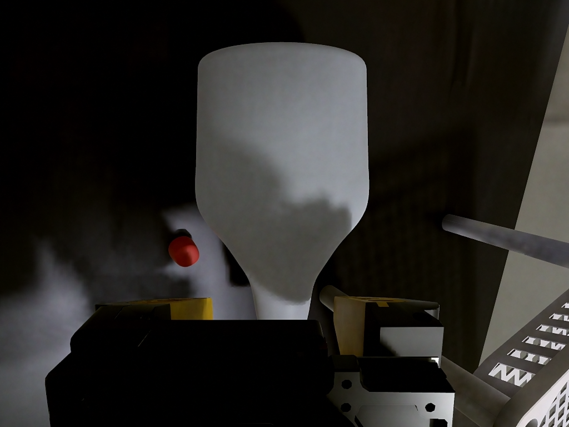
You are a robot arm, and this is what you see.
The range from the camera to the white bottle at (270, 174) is 0.15 meters.
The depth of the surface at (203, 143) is 0.16 meters.
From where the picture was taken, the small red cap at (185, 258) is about 0.20 meters away.
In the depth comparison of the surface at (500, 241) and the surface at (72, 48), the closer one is the surface at (72, 48).
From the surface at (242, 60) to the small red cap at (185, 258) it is 0.11 meters.
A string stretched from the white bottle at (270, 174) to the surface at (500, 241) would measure 0.23 meters.
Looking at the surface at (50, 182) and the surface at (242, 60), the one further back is the surface at (50, 182).
